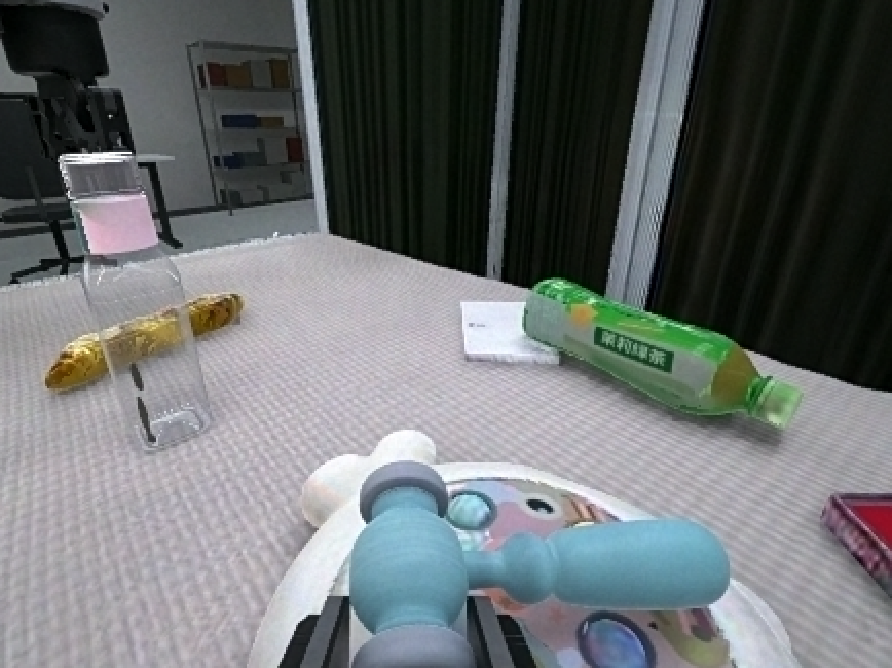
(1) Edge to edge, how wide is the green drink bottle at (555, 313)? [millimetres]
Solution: Roughly 63 millimetres.
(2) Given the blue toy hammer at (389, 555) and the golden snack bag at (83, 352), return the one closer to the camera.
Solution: The blue toy hammer is closer.
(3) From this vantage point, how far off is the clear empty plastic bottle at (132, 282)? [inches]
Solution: 11.8 inches from the camera.
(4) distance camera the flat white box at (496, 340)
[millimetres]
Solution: 478 millimetres from the camera.
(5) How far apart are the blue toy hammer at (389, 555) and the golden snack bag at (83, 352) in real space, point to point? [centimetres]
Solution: I get 42.3 centimetres.
